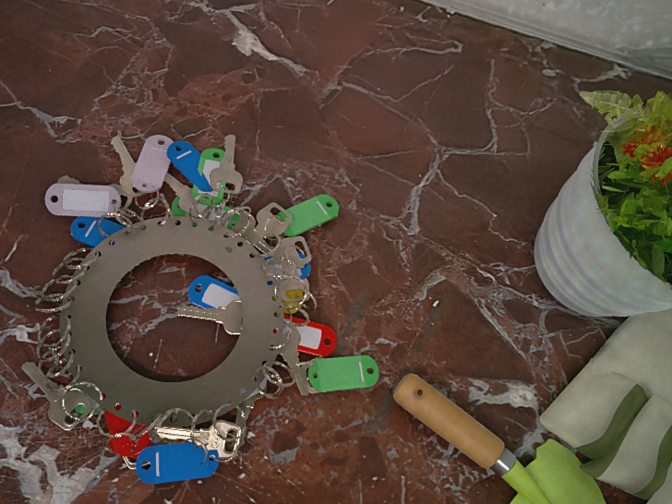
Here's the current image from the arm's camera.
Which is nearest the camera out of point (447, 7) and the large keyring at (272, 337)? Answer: the large keyring at (272, 337)
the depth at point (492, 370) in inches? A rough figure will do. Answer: 18 inches
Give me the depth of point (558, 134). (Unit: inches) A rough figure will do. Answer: 22 inches
